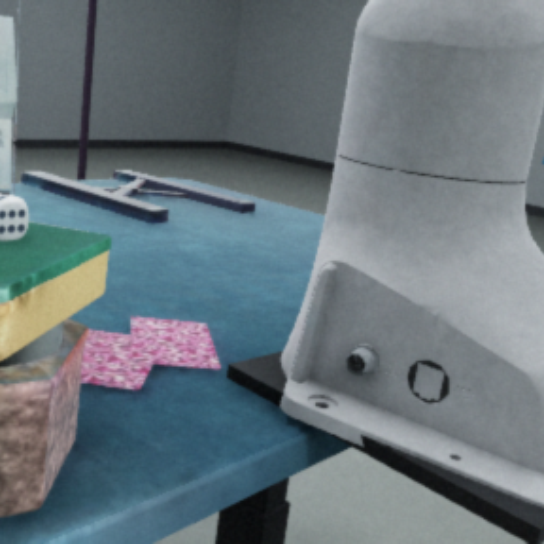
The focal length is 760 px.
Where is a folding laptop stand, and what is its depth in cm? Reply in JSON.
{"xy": [144, 210], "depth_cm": 88.6}
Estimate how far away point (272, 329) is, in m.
0.577
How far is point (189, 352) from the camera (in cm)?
50.6
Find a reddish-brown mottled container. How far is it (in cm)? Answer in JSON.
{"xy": [25, 429], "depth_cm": 30.3}
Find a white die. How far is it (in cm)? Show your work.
Position in the image: (14, 210)
Endpoints: (0, 195), (0, 239)
Span in pixels = 239 - 195 = 44 px
True span ~ 2.0 cm
Depth = focal length * true span / span in pixels = 760 * 2.0 / 44 = 34.5 cm
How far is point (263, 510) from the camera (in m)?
1.011
